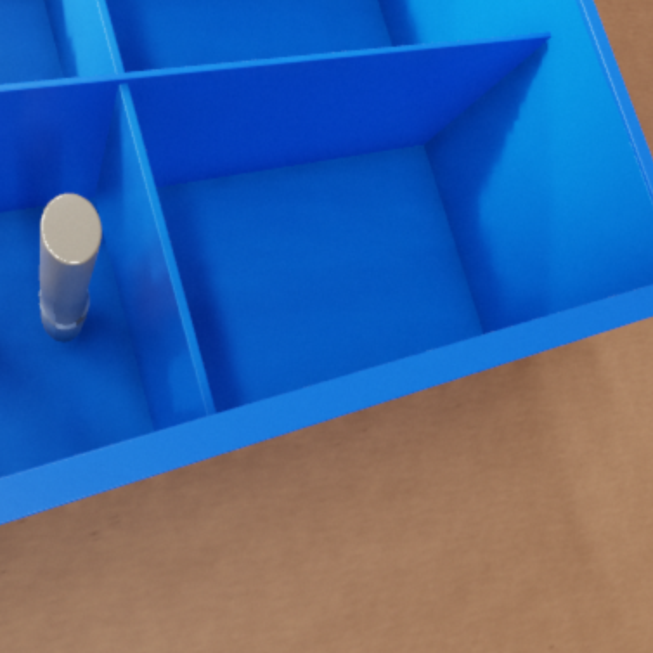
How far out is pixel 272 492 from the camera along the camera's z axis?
0.34m

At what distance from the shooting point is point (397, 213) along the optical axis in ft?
1.25

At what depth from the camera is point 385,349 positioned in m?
0.37

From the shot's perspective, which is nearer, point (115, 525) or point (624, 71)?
point (115, 525)

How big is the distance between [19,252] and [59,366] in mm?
50

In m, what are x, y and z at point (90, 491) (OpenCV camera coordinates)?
(-0.054, 0.037, 0.186)

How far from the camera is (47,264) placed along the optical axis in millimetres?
207

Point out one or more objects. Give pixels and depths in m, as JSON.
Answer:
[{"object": "silver upright rod", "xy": [73, 274], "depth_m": 0.206}]

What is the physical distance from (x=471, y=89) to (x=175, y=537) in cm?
22.4

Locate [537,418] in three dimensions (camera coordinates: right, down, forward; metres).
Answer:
(0.106, 0.044, 0.391)

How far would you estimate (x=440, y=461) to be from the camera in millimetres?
370

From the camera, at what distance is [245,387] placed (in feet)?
1.12

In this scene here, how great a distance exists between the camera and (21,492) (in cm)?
18.1

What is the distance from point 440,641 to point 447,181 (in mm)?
212

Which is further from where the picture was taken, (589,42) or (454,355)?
(589,42)

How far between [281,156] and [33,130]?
4.91 inches

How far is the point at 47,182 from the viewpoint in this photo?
0.30 meters

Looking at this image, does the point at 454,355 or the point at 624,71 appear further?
the point at 624,71
